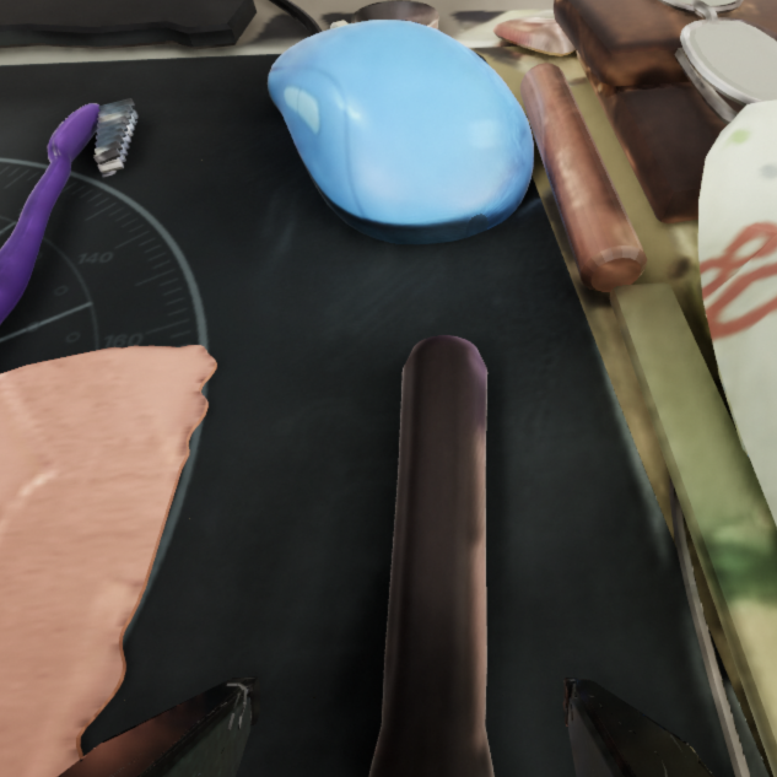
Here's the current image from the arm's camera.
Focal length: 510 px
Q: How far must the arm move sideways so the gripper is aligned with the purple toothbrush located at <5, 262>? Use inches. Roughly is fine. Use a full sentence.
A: Laterally, the purple toothbrush located at <5, 262> lies away from the gripper tips by 5 inches left.
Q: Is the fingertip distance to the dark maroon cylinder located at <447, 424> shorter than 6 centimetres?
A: Yes.
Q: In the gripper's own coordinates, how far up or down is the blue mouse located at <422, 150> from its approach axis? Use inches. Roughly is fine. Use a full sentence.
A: In the gripper's frame, the vertical correction needed to align with the blue mouse located at <422, 150> is 4 inches up.
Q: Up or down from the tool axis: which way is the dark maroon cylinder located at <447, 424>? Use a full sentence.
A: For pointing at the dark maroon cylinder located at <447, 424>, the required vertical shift in the gripper frame is up.
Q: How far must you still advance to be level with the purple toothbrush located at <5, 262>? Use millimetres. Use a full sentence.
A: Along the gripper's pointing direction, the purple toothbrush located at <5, 262> lies ahead of the fingertips by 75 millimetres.
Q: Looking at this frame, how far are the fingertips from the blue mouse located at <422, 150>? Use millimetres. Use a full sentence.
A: The straight-line distance between the gripper tips and the blue mouse located at <422, 150> is 127 millimetres.
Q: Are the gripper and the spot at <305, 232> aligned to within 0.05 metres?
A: No.
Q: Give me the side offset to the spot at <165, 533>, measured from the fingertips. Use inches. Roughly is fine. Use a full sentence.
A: Relative to the jaws, the side-to-side position of the spot at <165, 533> is 2 inches left.
